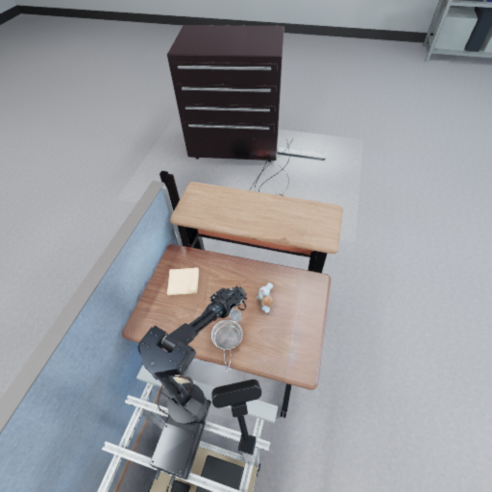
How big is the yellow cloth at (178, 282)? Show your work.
Real size ≈ 10.5 cm
Edges: (168, 282), (197, 282)
Size in the image = 197 - 168 = 29 px
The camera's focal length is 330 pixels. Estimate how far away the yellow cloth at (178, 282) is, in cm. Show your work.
Depth = focal length · real size / size in the image = 330 · 10.5 / 29 = 119.5 cm
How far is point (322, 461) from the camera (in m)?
1.361
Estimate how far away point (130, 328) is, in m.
1.072
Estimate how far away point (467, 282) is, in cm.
185.7
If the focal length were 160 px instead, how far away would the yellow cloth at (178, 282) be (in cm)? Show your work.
Depth = focal length · real size / size in the image = 160 · 10.5 / 29 = 57.9 cm
